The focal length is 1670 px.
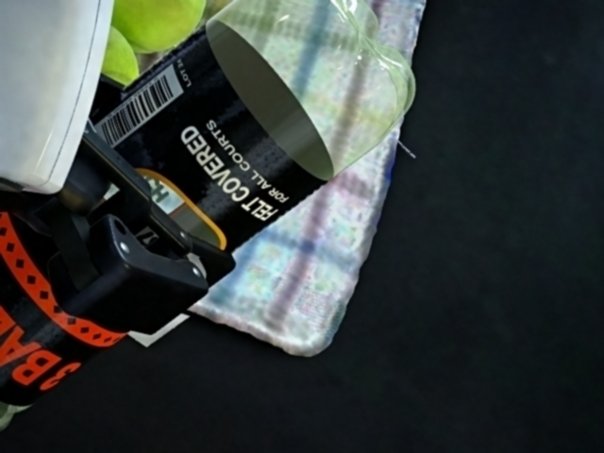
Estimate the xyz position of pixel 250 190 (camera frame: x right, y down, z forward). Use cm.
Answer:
(-1.8, -1.3, 59.6)

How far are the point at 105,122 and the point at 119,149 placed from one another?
16 millimetres

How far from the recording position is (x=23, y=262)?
0.610 metres

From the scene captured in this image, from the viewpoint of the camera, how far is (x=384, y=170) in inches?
34.93

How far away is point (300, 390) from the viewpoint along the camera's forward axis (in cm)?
82.4

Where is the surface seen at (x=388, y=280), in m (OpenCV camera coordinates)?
(0.044, 0.028, 0.858)

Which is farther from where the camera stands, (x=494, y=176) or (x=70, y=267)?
(x=494, y=176)

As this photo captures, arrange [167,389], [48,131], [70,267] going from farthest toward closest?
[167,389] > [70,267] > [48,131]

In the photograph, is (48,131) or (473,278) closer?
(48,131)

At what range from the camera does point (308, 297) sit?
33.34 inches

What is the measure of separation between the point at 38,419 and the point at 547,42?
359mm

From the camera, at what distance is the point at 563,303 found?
0.859 metres

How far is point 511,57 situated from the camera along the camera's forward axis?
936 mm

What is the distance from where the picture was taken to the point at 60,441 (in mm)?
801

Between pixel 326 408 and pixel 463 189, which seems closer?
pixel 326 408

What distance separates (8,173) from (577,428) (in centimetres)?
46.1

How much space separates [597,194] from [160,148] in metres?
0.366

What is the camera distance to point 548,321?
0.853 m

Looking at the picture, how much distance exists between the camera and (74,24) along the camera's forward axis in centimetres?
43.5

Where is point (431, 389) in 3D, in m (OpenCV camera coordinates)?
(0.065, 0.081, 0.829)

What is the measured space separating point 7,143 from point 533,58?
551 mm

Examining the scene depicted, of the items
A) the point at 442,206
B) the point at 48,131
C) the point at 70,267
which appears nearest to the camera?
the point at 48,131

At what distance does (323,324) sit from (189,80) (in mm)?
274
